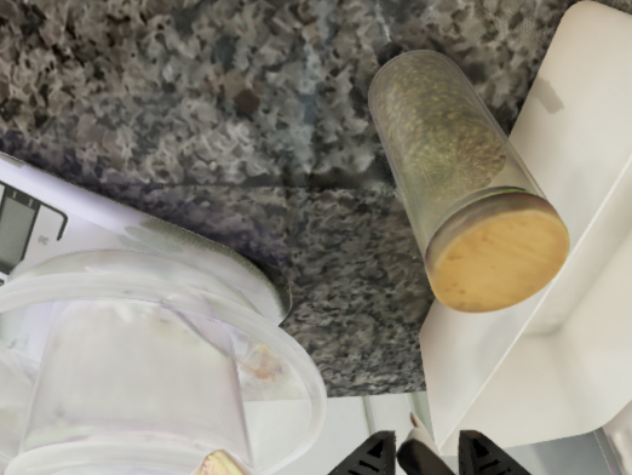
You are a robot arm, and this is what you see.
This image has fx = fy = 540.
The spice jar at pixel (530, 251): more than 28cm from the lens or not? True or false? false
The spot at (597, 194): more than 50cm from the lens or not? True or false? false
The spot at (367, 441): more than 4cm from the lens or not? True or false? true
The spot at (592, 215): more than 10cm from the lens or not? True or false? true
The utensil at pixel (423, 471): more than 20cm from the lens or not? True or false? false
The spot at (493, 299): more than 8cm from the lens or not? True or false? true
Which one is closer to the lens, the spot at (3, 211) or the spot at (283, 280), in this image? the spot at (3, 211)
